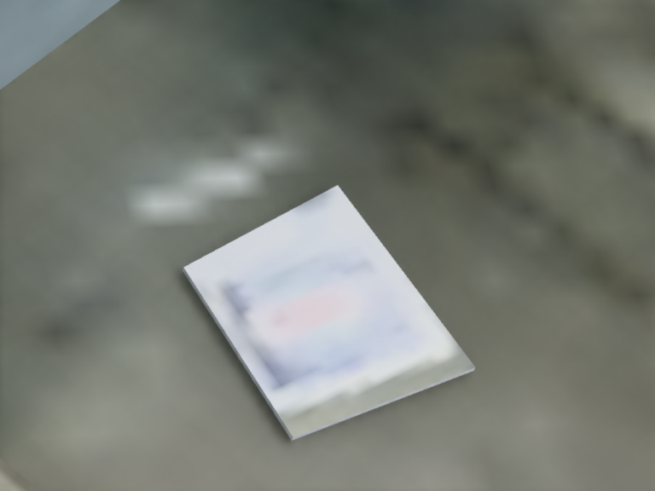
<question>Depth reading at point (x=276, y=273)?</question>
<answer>53.4 cm.</answer>
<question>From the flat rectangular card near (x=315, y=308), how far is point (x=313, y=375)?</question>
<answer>1.8 cm.</answer>
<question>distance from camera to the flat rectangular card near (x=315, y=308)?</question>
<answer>53.1 cm.</answer>
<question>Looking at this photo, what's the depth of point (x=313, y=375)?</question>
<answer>52.0 cm.</answer>
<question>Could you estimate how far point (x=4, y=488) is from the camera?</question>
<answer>29.9 cm.</answer>
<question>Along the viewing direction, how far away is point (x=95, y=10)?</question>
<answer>39.9 cm.</answer>
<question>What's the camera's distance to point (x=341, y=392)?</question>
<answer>52.0 cm.</answer>
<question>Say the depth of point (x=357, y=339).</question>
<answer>52.9 cm.</answer>
